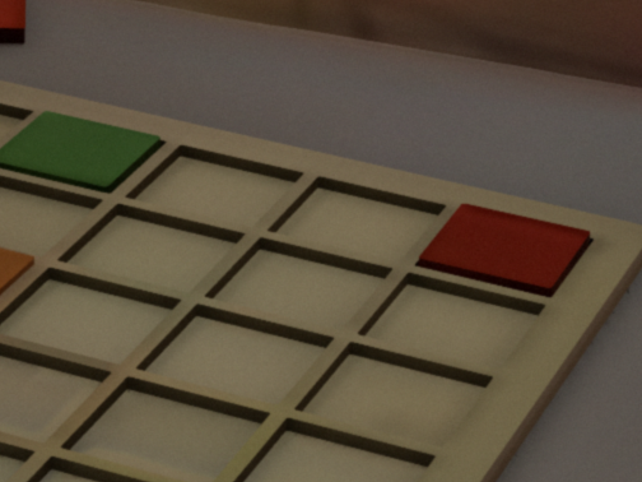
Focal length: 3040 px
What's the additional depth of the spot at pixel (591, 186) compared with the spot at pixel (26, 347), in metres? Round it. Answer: 0.08 m
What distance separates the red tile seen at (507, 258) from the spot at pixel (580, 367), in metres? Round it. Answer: 0.03 m
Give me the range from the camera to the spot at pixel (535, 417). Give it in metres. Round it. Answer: 0.52 m
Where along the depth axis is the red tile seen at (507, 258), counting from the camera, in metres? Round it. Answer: 0.56 m
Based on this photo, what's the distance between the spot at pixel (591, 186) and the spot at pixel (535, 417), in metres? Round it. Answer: 0.09 m
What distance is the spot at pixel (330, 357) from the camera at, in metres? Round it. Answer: 0.52 m
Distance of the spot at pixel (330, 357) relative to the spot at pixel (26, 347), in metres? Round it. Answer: 0.05 m
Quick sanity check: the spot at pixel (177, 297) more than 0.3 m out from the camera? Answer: yes
